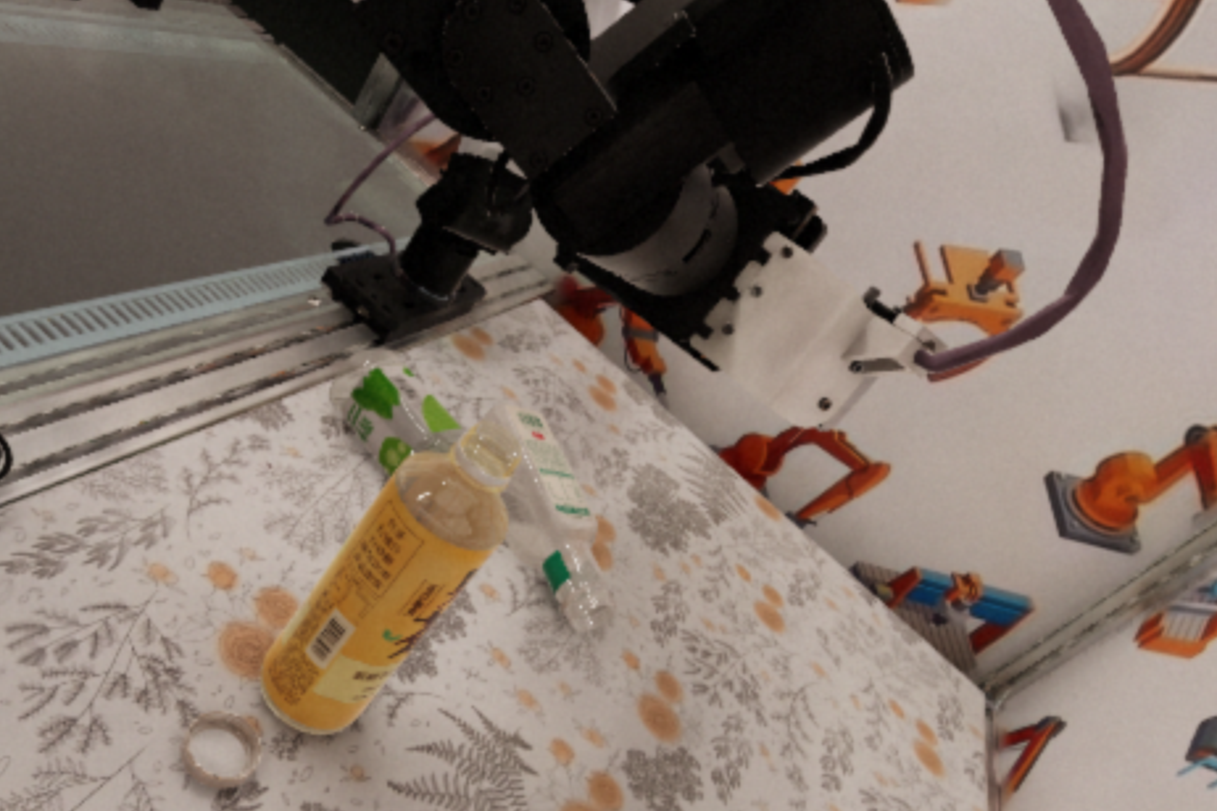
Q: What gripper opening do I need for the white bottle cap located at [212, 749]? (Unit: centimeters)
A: Maybe 4.0 cm.
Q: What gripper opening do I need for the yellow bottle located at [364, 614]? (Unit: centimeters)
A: Maybe 6.1 cm.
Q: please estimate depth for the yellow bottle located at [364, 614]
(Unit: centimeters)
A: Its depth is about 46.9 cm.
